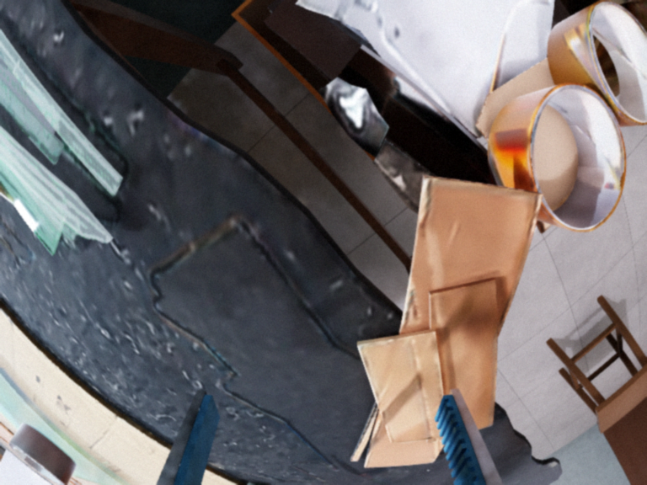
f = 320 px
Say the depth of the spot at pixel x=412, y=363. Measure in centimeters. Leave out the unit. 15.7
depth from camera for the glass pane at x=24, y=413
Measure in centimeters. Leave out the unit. 21.9
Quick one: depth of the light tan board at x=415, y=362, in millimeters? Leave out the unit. 157
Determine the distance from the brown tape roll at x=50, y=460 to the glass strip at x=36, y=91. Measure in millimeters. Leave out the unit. 423
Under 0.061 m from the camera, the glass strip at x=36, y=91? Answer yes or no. no
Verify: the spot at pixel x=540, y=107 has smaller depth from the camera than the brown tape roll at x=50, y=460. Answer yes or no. yes
